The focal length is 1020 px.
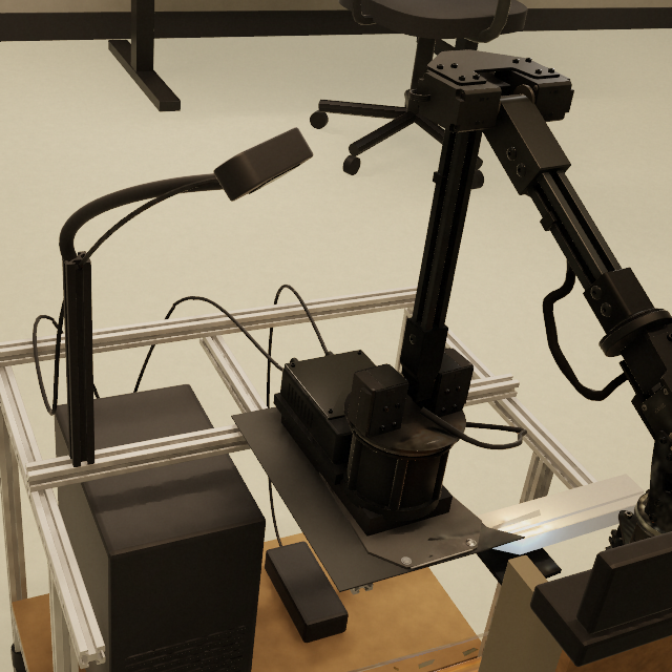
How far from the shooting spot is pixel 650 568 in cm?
35.0

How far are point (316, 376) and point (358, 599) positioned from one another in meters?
0.488

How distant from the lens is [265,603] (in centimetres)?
132.2

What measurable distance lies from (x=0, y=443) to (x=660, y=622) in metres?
0.924

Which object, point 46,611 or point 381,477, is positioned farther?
point 46,611

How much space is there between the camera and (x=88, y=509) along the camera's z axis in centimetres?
101.9

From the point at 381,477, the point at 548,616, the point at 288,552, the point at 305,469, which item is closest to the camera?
the point at 548,616

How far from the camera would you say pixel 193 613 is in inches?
41.08

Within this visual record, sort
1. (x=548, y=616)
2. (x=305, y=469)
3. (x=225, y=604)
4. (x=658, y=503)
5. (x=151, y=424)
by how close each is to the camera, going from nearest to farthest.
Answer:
(x=548, y=616), (x=658, y=503), (x=305, y=469), (x=225, y=604), (x=151, y=424)

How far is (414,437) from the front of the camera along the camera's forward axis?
2.790ft

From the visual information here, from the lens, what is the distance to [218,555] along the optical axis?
1.014 meters

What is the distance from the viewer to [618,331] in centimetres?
61.6

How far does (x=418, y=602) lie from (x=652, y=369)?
2.671 ft

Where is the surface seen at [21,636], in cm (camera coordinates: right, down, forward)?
(-38.1, 36.5, 123.3)

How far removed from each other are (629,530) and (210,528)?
1.471ft

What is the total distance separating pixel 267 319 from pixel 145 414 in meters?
0.189

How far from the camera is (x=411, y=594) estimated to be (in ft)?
4.470

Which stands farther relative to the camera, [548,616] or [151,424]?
[151,424]

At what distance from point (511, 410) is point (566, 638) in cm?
78.2

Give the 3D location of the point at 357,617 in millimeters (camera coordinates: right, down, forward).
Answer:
(28, 365, 1318)

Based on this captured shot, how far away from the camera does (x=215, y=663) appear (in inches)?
43.31

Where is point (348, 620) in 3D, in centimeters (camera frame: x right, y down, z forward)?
(1.6, 36.7, 131.3)

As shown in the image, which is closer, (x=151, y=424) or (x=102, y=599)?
(x=102, y=599)
